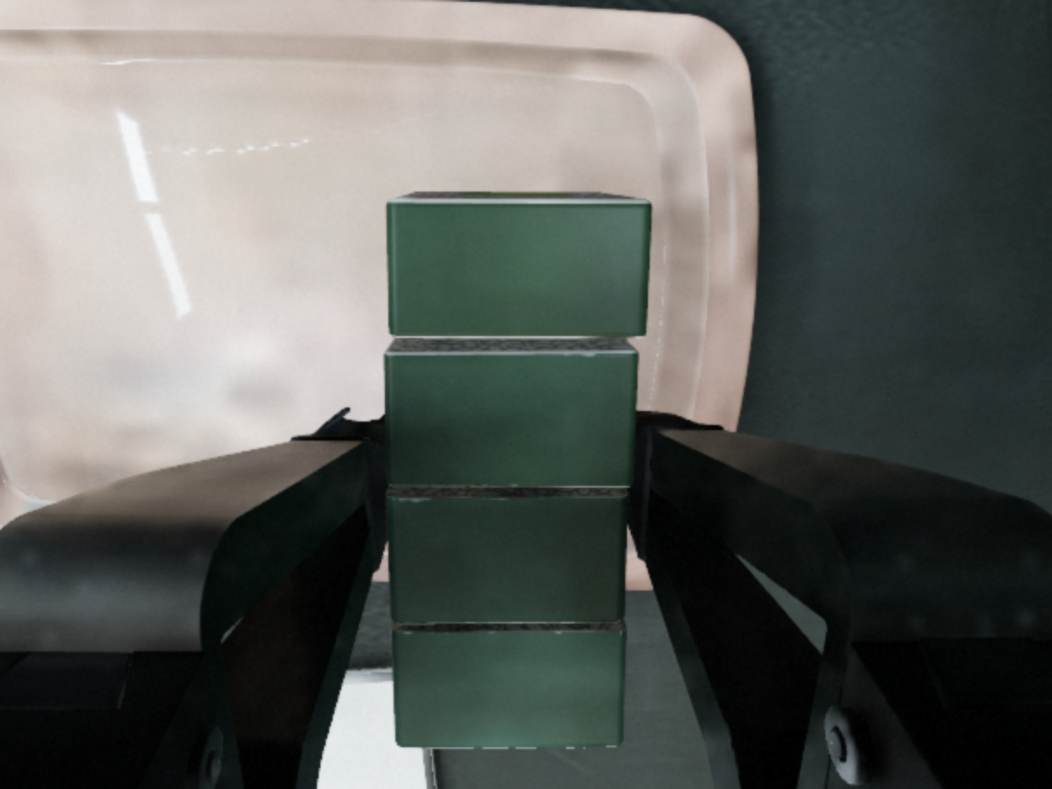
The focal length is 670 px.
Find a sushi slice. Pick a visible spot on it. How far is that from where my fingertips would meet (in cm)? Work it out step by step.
Where the fingertips would meet: at (504, 421), depth ~ 13.3 cm
Sushi slice: at (495, 695), depth ~ 10.6 cm
Ahead = object depth - fingertip depth = 10.6 - 13.3 = -2.7 cm
Right of the fingertips ~ -0.2 cm
Down from the fingertips ~ 3.9 cm
Straight-line distance = sqrt(ahead**2 + right**2 + down**2) = sqrt((-2.7)**2 + (-0.2)**2 + 3.9**2) = 4.7 cm
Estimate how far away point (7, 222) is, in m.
0.179
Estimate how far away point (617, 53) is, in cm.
16.1
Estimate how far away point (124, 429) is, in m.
0.189
